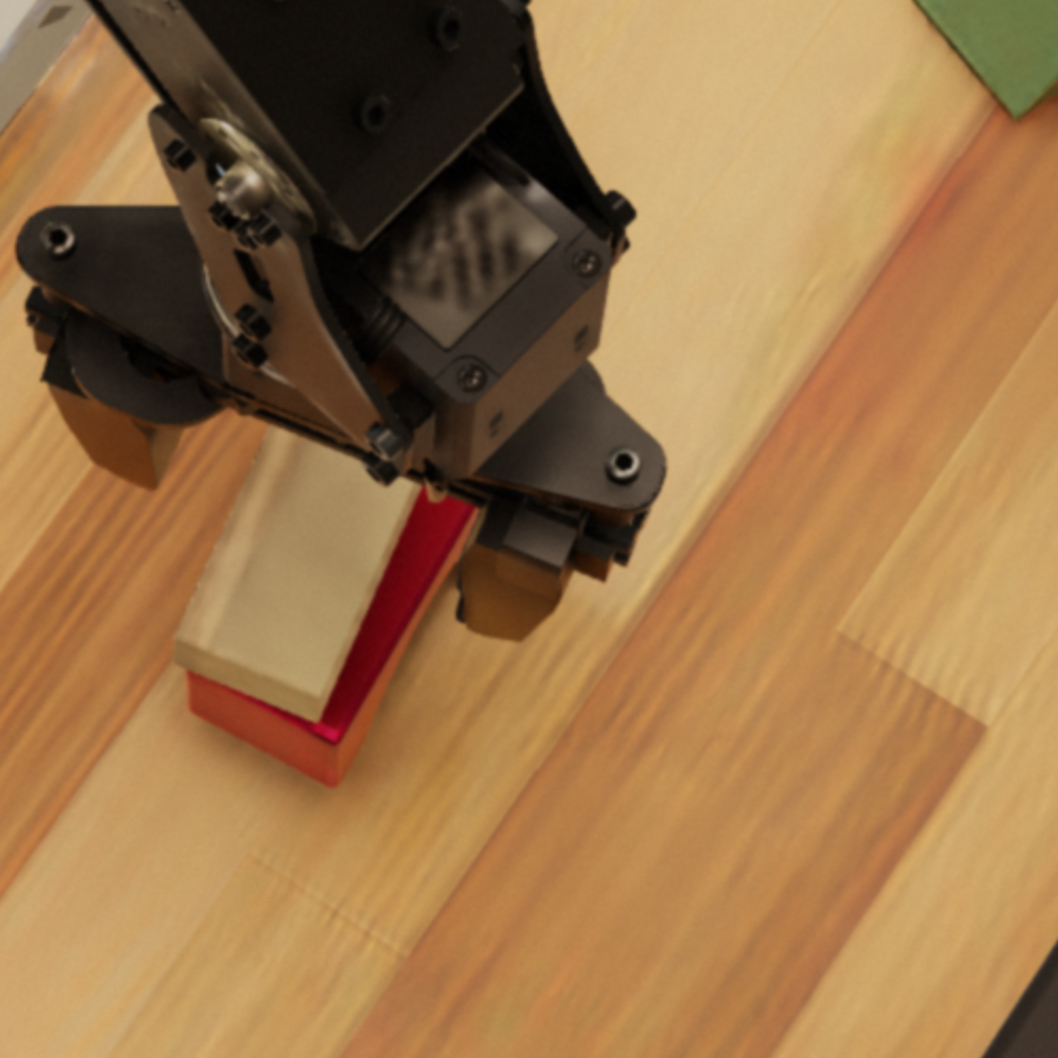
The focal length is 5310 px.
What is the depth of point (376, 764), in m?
0.885
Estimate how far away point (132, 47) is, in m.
0.677
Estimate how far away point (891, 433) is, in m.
0.900
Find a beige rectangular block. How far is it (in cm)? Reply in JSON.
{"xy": [302, 535], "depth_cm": 84.8}
